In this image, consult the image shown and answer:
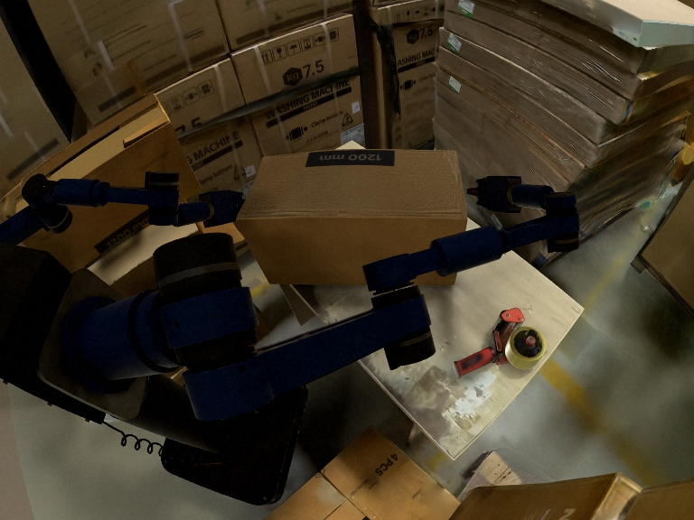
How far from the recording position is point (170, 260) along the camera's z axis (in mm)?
296

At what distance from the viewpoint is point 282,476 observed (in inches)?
45.04

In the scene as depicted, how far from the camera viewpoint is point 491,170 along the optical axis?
1.656 meters

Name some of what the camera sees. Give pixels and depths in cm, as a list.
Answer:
- brown cardboard box [356, 227]: 83.1 cm

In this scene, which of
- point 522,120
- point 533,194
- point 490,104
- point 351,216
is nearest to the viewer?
point 533,194

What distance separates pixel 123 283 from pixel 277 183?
2.084 ft

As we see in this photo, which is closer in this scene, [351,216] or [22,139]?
[351,216]

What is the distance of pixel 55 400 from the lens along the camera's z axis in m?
0.372

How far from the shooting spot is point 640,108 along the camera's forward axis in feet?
2.917

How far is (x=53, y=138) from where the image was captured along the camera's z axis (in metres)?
0.949

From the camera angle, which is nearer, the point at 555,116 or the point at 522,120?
the point at 555,116

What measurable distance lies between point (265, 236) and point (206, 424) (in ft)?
1.855

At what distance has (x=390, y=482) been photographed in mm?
1110

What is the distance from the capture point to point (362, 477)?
3.719ft

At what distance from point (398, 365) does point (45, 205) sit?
833 millimetres

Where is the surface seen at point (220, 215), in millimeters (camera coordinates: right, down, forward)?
(-298, -106, 813)

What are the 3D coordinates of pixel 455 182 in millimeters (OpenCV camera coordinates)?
(267, -190, 846)

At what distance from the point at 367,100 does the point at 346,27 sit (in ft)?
1.844
